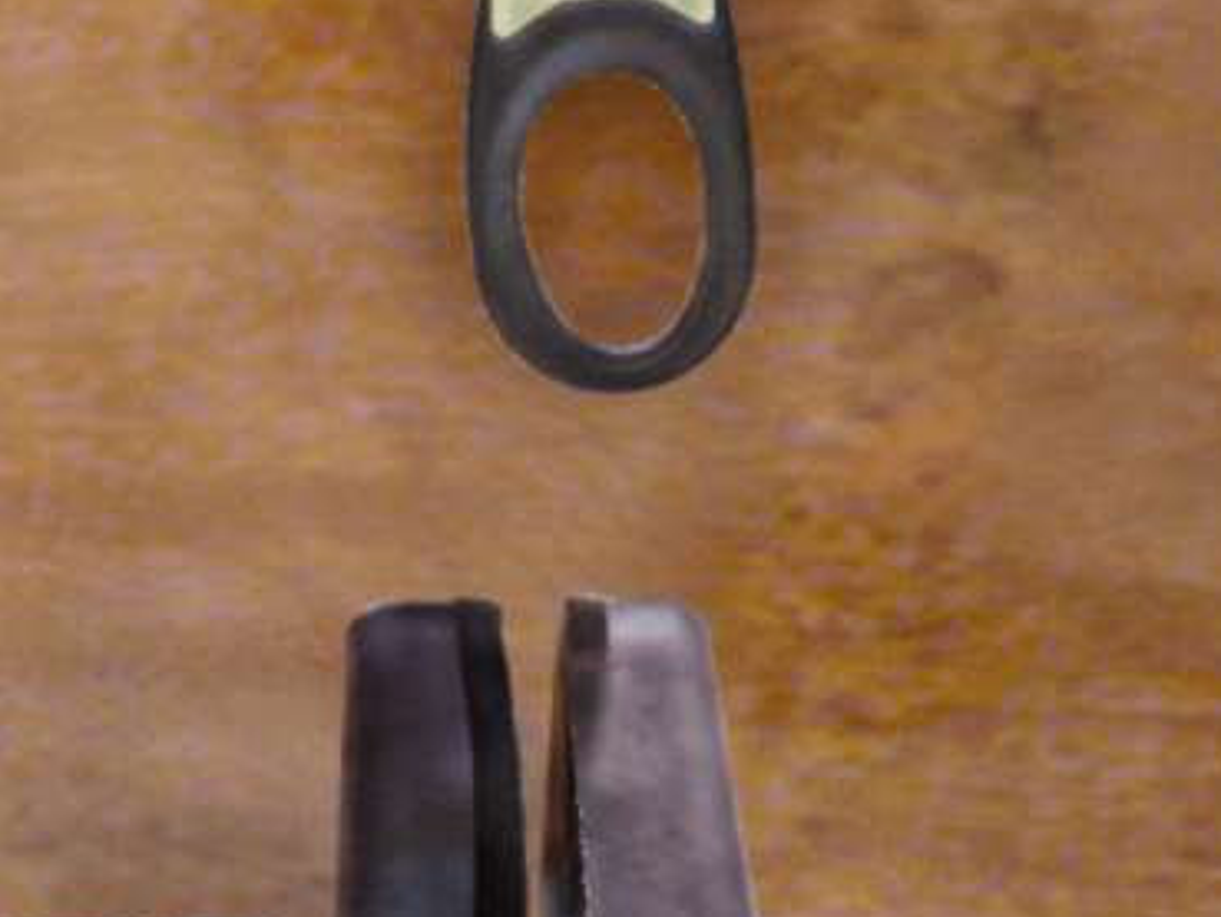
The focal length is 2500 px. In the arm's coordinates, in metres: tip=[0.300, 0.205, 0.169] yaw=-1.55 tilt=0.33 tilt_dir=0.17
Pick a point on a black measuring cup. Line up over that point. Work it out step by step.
Black measuring cup: at (590, 1)
Spot straight below the gripper: (550, 155)
Offset right in the picture ≈ 0.003 m
Offset up in the picture ≈ 0.020 m
Picture right, in the arm's axes = (cos(yaw), sin(yaw)) = (cos(-1.55), sin(-1.55)) = (0.021, -1.000)
Picture up, in the arm's axes = (-sin(yaw), cos(yaw)) = (1.000, 0.021)
Move = offset right · picture right + offset up · picture up = 0.003 · (0.021, -1.000) + 0.020 · (1.000, 0.021) = (0.020, -0.003) m
New position = tip + move = (0.300, 0.205) + (0.020, -0.003) = (0.320, 0.202) m
Length of the move = √(0.020² + (-0.003)²) = 0.02022 m
Lined up to begin with (within 0.02 m)? 0.02022 ≥ 0.02, so no
